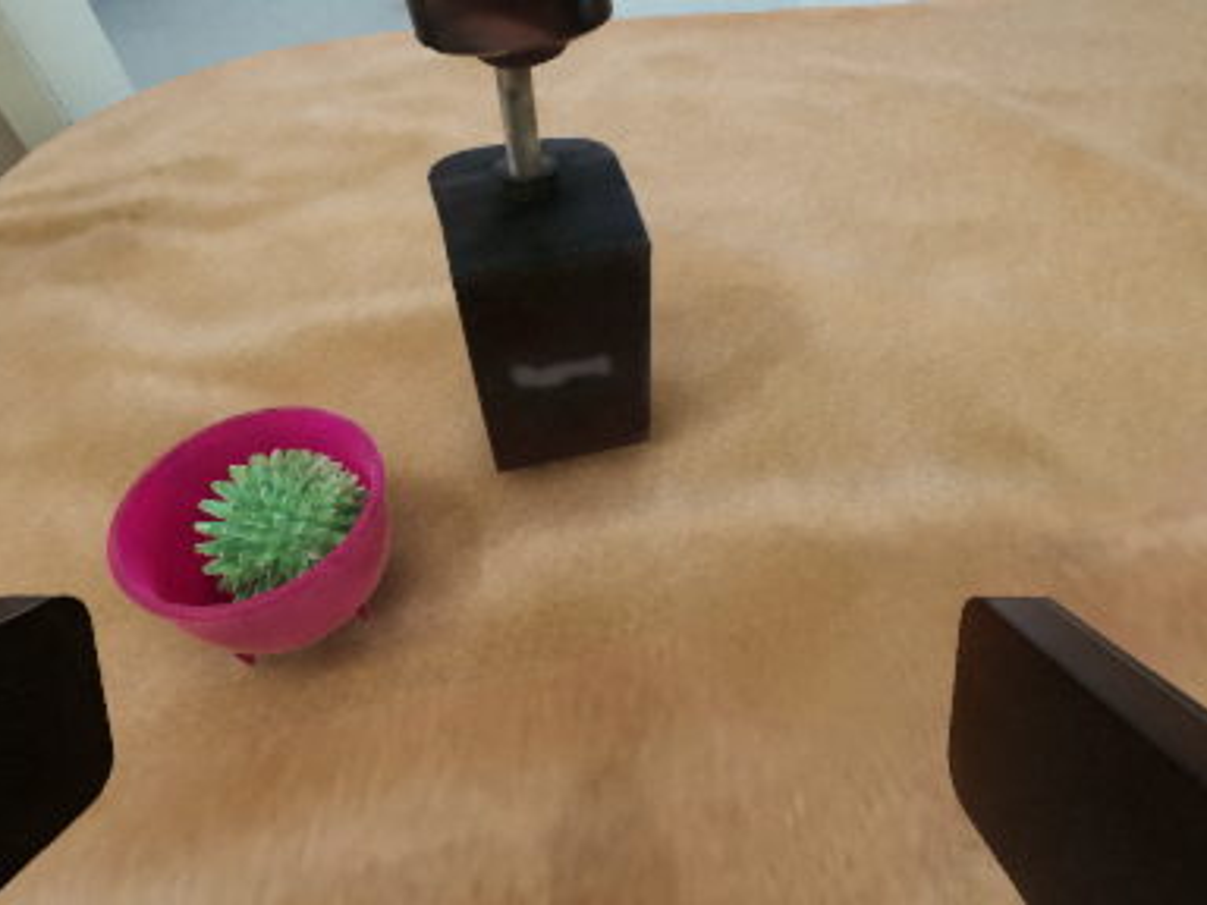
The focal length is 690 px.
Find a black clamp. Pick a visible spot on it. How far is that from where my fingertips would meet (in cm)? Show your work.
Where the fingertips would meet: at (542, 622), depth ≈ 8.2 cm
Black clamp: at (529, 315), depth ≈ 16.4 cm
Forward = object depth - fingertip depth = 16.4 - 8.2 = 8.2 cm
Right of the fingertips ≈ -1.3 cm
Down from the fingertips ≈ -5.2 cm
Distance = √(forward² + right² + down²) = √(8.2² + (-1.3)² + (-5.2)²) = 9.8 cm
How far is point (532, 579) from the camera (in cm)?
18.2
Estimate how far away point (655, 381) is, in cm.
23.3
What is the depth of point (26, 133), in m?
1.453
